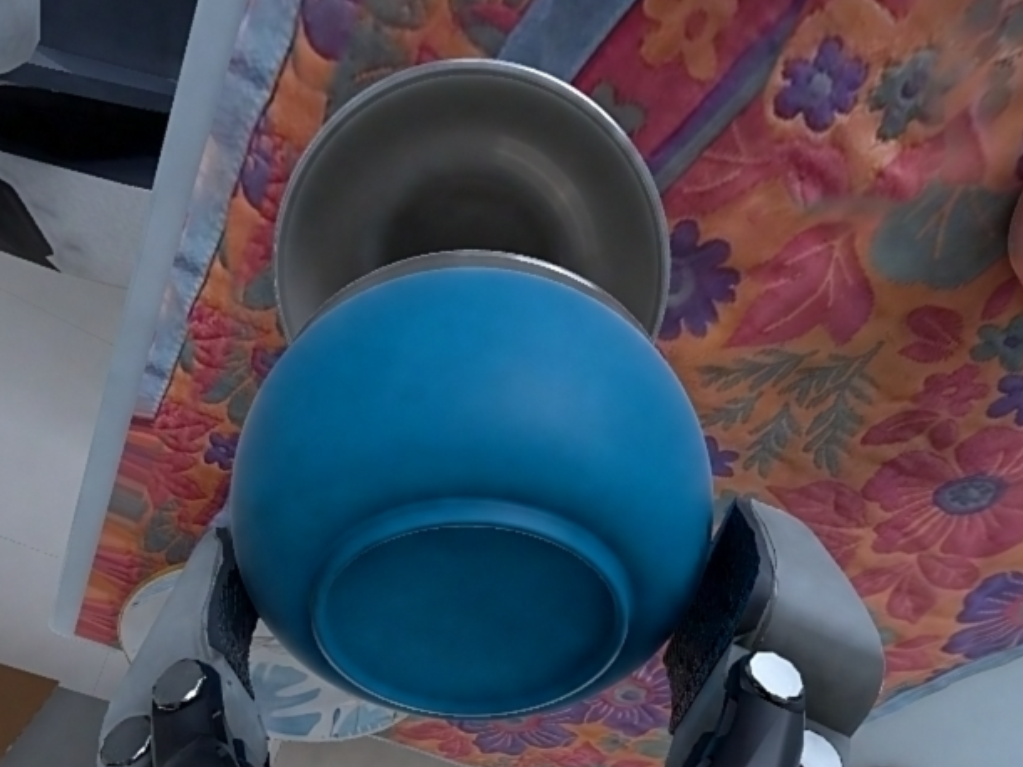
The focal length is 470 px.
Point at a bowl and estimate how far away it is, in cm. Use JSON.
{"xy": [529, 424], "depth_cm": 7.5}
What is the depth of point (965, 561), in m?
0.289
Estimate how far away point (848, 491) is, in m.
0.261
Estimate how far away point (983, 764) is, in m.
0.445
